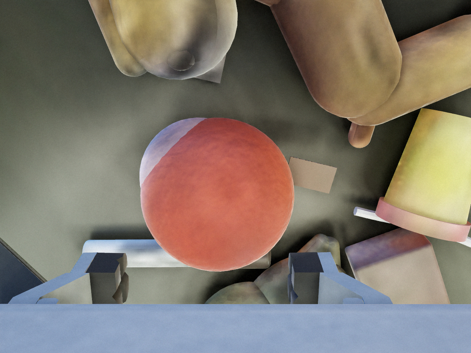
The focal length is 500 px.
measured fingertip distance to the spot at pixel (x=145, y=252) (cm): 10.3
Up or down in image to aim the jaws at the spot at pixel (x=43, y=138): up
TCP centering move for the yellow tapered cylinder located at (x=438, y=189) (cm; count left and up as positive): (-10.7, +0.8)
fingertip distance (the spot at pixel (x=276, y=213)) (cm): 4.9
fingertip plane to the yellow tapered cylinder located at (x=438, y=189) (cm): 6.3
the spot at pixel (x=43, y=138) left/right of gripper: left
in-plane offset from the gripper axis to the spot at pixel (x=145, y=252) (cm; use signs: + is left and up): (+4.0, -3.8)
